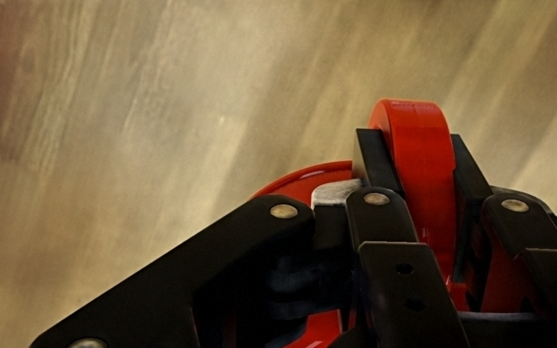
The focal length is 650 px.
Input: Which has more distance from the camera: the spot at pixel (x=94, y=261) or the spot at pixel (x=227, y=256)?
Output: The spot at pixel (x=94, y=261)
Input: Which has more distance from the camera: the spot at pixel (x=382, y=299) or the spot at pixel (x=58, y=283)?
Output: The spot at pixel (x=58, y=283)
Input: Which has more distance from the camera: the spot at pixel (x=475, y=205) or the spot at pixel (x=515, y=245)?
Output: The spot at pixel (x=475, y=205)
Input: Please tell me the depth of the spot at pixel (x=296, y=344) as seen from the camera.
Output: 166 millimetres
